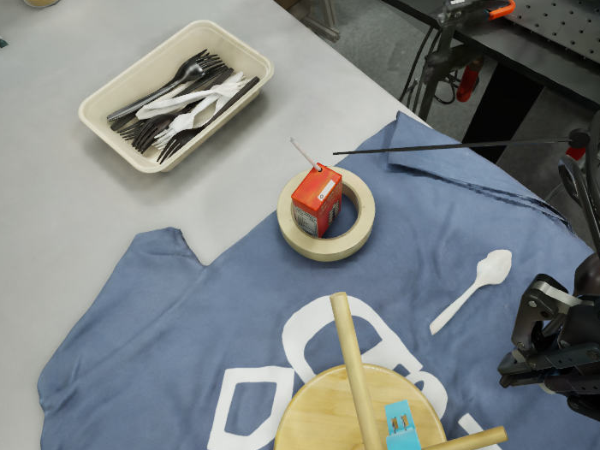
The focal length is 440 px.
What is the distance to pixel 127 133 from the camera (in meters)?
0.584

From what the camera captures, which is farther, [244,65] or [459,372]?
[244,65]

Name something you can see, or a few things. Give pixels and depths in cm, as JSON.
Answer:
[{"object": "beige masking tape roll", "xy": [284, 209], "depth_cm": 50.2}, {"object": "white plastic spoon", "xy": [497, 266], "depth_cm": 47.5}, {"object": "white plastic fork", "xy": [225, 91], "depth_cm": 59.3}, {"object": "red drink carton", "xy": [313, 197], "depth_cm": 43.9}]

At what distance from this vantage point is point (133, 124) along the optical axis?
1.948ft

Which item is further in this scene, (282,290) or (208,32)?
(208,32)

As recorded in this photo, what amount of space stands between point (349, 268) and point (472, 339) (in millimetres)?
150

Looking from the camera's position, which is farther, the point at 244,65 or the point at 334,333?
the point at 244,65

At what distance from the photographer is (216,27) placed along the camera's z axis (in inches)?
23.60

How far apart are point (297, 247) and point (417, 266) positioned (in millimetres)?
138

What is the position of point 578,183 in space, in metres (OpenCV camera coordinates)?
(0.133, -0.020, 0.199)

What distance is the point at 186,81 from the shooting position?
1.982 ft

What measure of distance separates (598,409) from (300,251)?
0.303 metres

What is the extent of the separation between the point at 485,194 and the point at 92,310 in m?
0.468

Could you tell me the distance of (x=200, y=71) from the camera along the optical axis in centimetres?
60.3

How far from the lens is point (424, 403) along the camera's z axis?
16.51 inches

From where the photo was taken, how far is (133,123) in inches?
23.66

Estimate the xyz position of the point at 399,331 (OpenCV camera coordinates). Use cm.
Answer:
(10.6, 11.3, 46.1)

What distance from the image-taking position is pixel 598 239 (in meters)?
0.182
